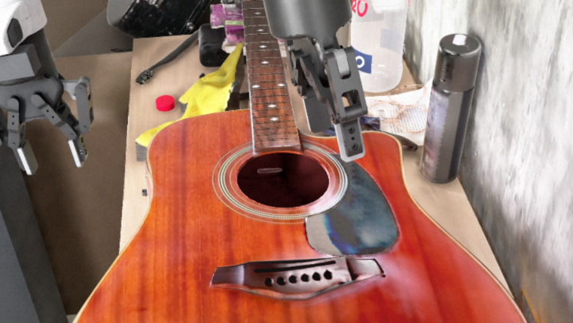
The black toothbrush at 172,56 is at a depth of 121.6 cm.
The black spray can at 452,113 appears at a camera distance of 90.8 cm.
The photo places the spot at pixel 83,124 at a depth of 84.1 cm.
